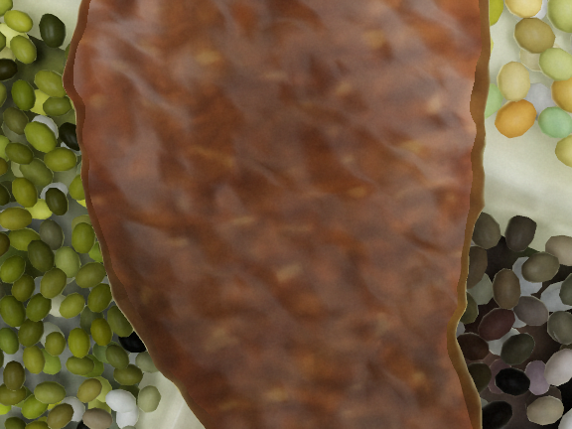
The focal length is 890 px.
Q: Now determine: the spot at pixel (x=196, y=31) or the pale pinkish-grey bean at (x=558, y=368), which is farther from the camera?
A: The pale pinkish-grey bean at (x=558, y=368)
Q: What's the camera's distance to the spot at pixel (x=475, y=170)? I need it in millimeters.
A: 129 millimeters
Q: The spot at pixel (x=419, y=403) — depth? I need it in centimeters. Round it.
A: 13 centimeters
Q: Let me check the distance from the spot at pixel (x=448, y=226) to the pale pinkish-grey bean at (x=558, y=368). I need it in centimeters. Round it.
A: 4 centimeters
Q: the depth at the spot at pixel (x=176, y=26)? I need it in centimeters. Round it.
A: 13 centimeters
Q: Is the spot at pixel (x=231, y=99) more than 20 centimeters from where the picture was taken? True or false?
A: False
